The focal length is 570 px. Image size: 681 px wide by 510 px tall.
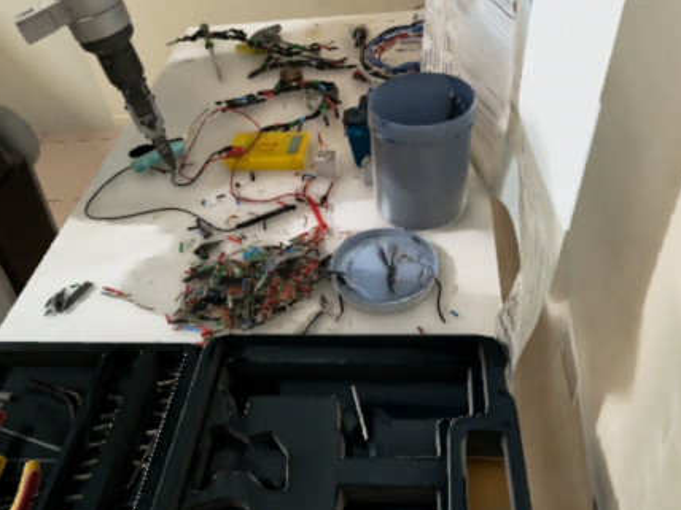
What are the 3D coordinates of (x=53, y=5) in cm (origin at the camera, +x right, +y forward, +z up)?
(-33.5, 68.9, 28.9)

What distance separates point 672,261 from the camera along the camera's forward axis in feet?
1.237

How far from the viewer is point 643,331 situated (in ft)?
1.406

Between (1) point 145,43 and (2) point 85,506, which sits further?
(1) point 145,43

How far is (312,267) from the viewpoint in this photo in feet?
2.435

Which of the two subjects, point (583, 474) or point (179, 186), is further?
point (179, 186)

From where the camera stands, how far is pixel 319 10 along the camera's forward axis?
2393 millimetres

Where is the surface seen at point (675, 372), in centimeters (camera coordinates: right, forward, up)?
(22.2, 37.8, -7.9)

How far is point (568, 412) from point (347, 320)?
0.279 metres

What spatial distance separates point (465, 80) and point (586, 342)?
37.7 centimetres

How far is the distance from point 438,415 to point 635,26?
371mm

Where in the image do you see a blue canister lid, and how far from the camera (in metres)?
(357, 250), 0.773 metres

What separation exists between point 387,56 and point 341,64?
93mm

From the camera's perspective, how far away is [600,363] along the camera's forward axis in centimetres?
53.0

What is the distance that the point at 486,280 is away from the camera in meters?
0.715

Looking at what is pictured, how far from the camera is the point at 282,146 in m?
0.932

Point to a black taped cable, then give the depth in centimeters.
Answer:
[287, 127], 98.3 centimeters

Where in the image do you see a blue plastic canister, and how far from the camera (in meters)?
(401,112), 0.805 meters

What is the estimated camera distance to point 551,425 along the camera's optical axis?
2.496 ft

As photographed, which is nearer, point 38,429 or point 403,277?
point 38,429
